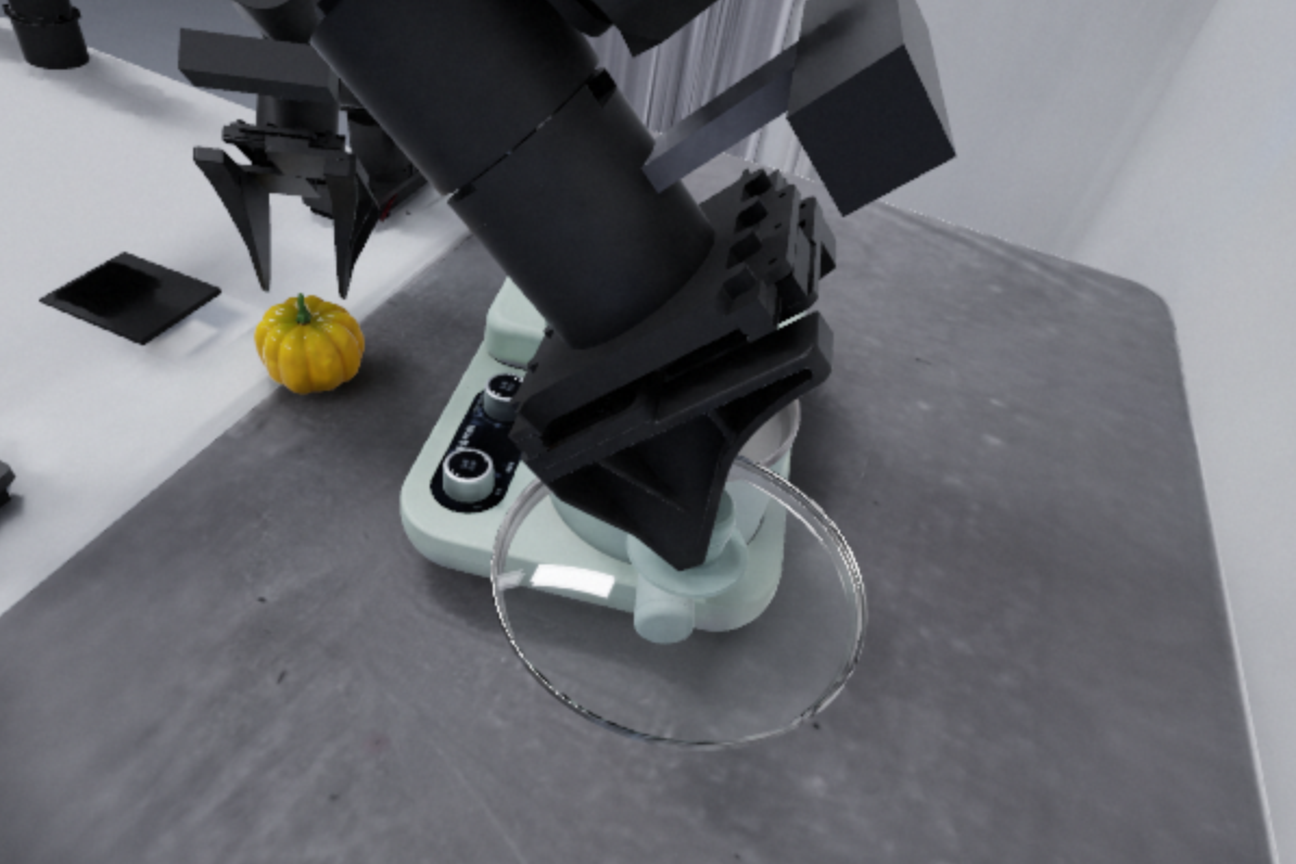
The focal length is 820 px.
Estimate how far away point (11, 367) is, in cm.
63.6
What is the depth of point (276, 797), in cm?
44.7
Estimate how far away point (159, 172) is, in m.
0.855
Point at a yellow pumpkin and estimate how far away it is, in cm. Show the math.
Pixel: (289, 339)
Edges: (264, 366), (355, 321)
Apparent size = √((355 - 264)² + (366 - 321)²) = 102 px
Physical size ≈ 7.9 cm
Depth = focal length × physical size / apparent size = 820 × 7.9 / 102 = 63.5 cm
